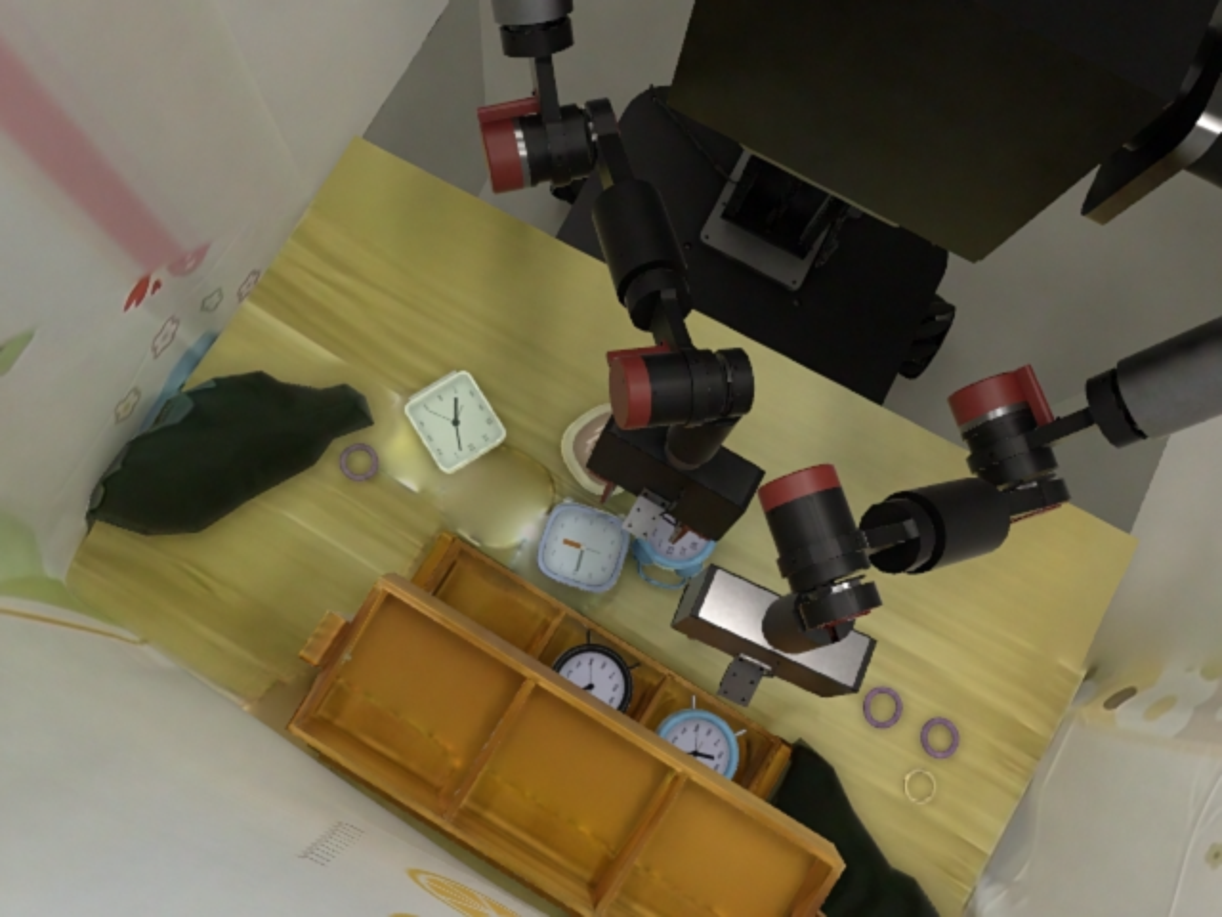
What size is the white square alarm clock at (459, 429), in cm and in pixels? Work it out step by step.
Actual size ≈ 9.1 cm
Opposite edges: (431, 384), (477, 456)
Apparent size = √((477 - 431)² + (456 - 384)²) = 85 px
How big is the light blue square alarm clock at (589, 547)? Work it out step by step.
Actual size ≈ 8.9 cm
Opposite edges: (542, 532), (624, 559)
Apparent size = √((624 - 542)² + (559 - 532)²) = 86 px
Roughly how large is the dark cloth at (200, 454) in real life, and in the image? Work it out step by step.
Actual size ≈ 25.5 cm
Opposite edges: (93, 518), (316, 387)
Apparent size = √((316 - 93)² + (518 - 387)²) = 259 px
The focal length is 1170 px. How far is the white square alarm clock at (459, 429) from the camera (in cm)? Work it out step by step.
Depth = focal length × actual size / apparent size = 1170 × 9.1 / 85 = 125.3 cm
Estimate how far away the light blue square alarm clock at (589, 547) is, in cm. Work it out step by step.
Depth = focal length × actual size / apparent size = 1170 × 8.9 / 86 = 121.1 cm
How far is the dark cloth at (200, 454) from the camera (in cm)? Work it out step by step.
Depth = focal length × actual size / apparent size = 1170 × 25.5 / 259 = 115.2 cm
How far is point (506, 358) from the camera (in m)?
1.282
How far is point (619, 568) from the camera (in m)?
1.217
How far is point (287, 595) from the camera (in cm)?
122.5
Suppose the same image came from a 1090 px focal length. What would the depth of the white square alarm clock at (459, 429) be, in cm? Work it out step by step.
Depth = focal length × actual size / apparent size = 1090 × 9.1 / 85 = 116.7 cm
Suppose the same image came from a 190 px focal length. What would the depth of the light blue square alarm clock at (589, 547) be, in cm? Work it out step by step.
Depth = focal length × actual size / apparent size = 190 × 8.9 / 86 = 19.7 cm
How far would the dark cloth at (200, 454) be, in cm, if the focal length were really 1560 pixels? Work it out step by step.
Depth = focal length × actual size / apparent size = 1560 × 25.5 / 259 = 153.6 cm
